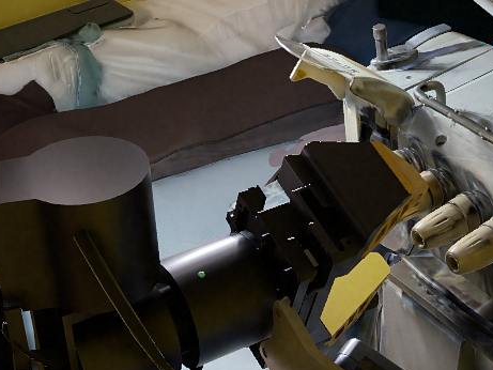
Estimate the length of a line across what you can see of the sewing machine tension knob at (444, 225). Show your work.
Real size ≈ 3.7 cm
Edge pixels: (415, 243), (474, 208)
Size in pixels = √((474 − 415)² + (243 − 208)²) = 69 px
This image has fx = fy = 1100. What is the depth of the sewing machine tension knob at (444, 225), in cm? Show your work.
Distance from the camera = focal length × real size / size in pixels = 1100 × 3.7 / 69 = 59.0 cm
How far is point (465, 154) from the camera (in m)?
0.613
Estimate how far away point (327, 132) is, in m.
0.856
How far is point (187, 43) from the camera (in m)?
1.074
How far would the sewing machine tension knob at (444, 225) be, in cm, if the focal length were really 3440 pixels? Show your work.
Distance from the camera = focal length × real size / size in pixels = 3440 × 3.7 / 69 = 184.5 cm
